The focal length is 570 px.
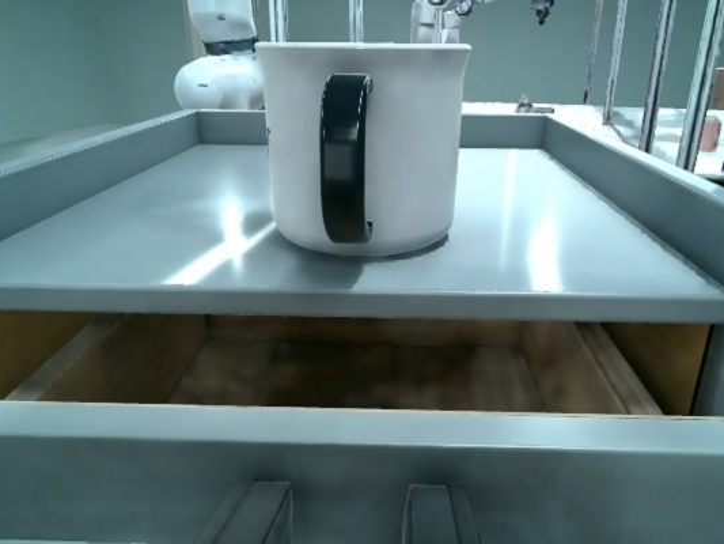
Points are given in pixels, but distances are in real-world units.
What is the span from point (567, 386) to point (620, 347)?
3.9 cm

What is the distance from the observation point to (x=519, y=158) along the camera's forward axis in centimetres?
47.6

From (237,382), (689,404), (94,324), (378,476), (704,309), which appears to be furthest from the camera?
(237,382)

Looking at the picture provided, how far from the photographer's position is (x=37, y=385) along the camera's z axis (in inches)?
10.80

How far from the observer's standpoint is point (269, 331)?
485 mm

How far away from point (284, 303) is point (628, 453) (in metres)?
0.131

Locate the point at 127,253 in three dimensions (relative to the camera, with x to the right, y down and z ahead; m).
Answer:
(-0.105, -0.008, 0.261)

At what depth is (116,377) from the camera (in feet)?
1.103

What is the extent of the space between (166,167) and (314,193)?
0.239 metres

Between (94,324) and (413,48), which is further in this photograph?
(94,324)

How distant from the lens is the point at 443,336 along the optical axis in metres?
0.476

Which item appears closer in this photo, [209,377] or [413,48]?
[413,48]

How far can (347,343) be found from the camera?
485 mm

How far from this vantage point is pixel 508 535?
0.558 feet

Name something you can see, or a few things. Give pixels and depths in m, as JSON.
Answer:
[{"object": "white cup", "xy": [344, 154], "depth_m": 0.196}]

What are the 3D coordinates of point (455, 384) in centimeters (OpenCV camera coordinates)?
(7.0, 8.4, 42.5)

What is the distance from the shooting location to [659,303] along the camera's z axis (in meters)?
0.214

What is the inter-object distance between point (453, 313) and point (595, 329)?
13.9 centimetres
